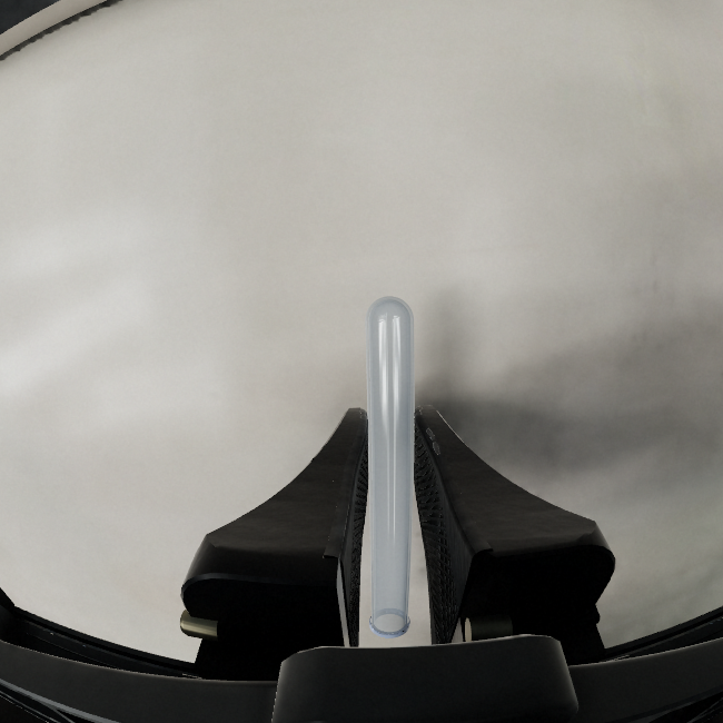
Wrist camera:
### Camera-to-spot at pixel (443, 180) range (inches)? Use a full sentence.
The estimated depth of the spot at pixel (443, 180) from the camera is 4.7 inches.

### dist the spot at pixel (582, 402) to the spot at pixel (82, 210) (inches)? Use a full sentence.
The estimated distance from the spot at pixel (82, 210) to the spot at pixel (582, 402) is 7.6 inches.

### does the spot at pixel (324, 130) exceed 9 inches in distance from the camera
No

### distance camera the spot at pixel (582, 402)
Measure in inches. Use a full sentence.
The spot at pixel (582, 402) lies at roughly 5.2 inches from the camera.

